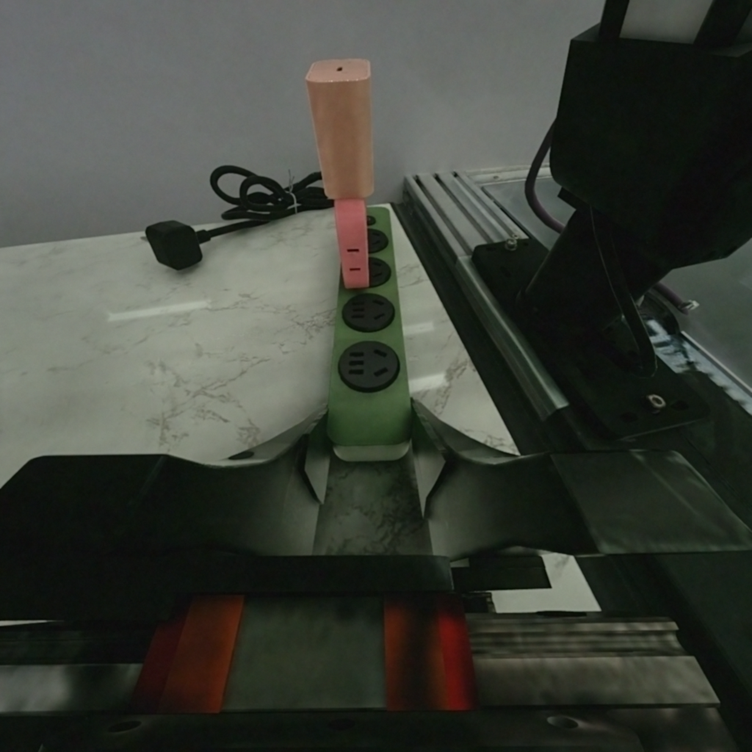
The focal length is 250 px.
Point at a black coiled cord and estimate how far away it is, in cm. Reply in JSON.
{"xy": [183, 250], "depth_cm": 23.0}
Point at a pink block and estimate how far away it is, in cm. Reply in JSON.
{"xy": [348, 224], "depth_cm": 13.6}
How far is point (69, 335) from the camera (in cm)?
20.4
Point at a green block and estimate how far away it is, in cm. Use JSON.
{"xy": [375, 426], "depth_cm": 12.7}
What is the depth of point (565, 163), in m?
0.125
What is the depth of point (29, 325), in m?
0.211
